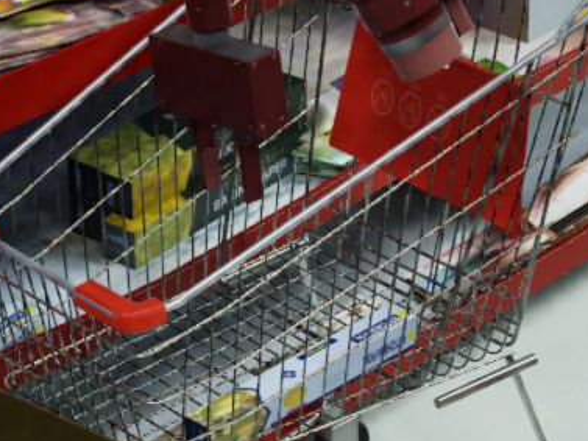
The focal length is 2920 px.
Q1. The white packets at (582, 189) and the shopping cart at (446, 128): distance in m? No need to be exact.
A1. 0.8 m

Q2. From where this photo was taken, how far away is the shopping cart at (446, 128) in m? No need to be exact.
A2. 3.2 m

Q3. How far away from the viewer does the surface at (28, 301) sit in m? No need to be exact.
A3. 3.3 m

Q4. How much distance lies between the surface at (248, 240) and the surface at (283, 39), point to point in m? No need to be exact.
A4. 0.6 m

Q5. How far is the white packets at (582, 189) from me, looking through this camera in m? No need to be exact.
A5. 3.9 m

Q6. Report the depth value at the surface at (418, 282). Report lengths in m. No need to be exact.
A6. 3.7 m

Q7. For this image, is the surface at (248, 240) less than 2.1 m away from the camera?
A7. no

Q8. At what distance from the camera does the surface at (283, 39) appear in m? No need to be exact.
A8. 3.9 m

